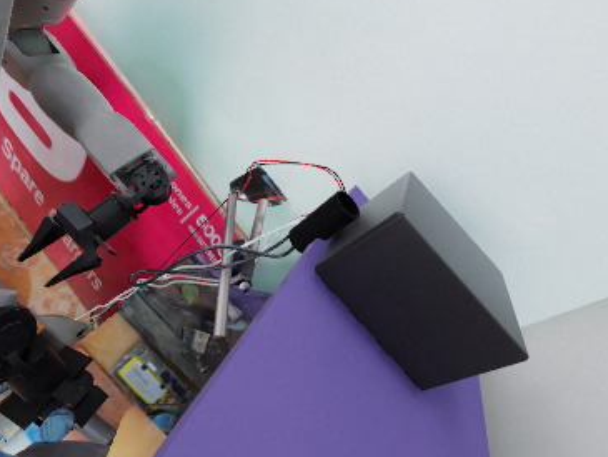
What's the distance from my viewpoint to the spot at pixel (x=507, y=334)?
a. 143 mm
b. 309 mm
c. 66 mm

b

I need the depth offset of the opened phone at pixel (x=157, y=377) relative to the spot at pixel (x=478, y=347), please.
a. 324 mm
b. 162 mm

a

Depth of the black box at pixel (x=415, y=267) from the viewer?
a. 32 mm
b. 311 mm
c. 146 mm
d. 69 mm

b

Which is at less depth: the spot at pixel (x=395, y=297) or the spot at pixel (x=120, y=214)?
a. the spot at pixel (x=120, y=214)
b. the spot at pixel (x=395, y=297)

b

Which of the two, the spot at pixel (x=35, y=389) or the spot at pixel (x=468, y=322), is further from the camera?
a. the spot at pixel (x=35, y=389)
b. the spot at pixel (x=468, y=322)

a

